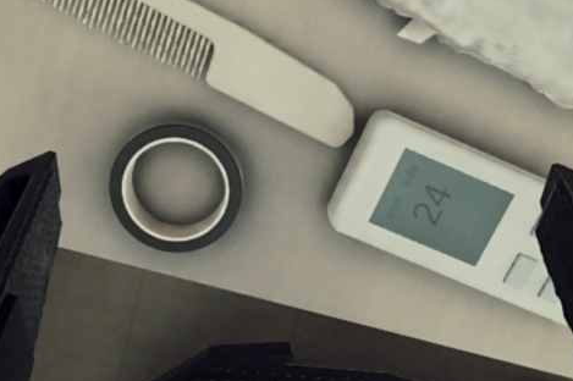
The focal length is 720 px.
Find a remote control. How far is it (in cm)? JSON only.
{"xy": [455, 219], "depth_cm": 28.3}
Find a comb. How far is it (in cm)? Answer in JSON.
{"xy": [244, 54], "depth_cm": 28.2}
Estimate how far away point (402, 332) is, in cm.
31.9
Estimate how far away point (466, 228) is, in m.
0.28
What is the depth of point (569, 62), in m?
0.26
